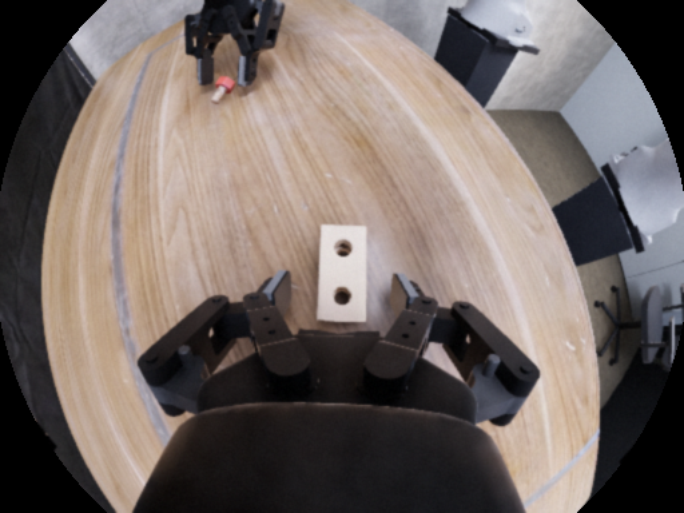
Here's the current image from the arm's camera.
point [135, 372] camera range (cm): 15
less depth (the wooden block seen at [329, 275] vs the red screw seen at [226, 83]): wooden block
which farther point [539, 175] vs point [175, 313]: point [539, 175]
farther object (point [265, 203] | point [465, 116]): point [465, 116]
